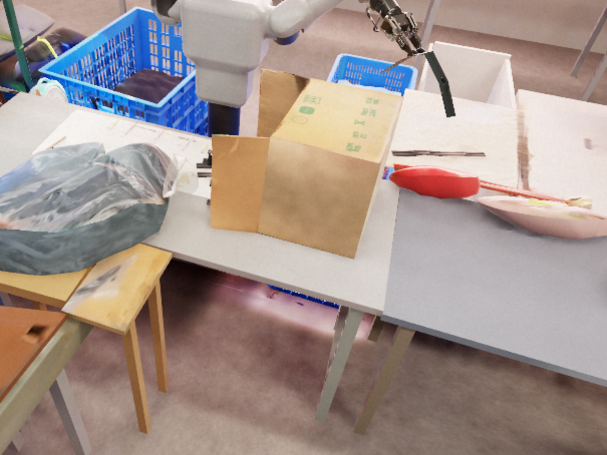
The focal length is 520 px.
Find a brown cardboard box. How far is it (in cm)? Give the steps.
Location: (331, 177)
Endpoints: (211, 141), (381, 178)
Span in the image = sqrt((381 - 211)**2 + (178 - 141)**2) = 174 px
True span ~ 45.6 cm
Distance = focal length * true span / span in the image = 520 * 45.6 / 174 = 136.3 cm
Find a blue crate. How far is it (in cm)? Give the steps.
Location: (359, 60)
Endpoints: (333, 66), (415, 82)
Span in the image = sqrt((415 - 333)**2 + (82 - 66)**2) = 84 px
True span ~ 41.4 cm
Distance = focal length * true span / span in the image = 520 * 41.4 / 84 = 256.3 cm
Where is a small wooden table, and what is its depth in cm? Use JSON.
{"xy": [109, 293], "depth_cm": 137.9}
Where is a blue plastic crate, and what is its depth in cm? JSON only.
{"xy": [144, 60], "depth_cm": 324.3}
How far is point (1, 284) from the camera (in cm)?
138.6
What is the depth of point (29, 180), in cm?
149.4
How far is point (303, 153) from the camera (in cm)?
136.9
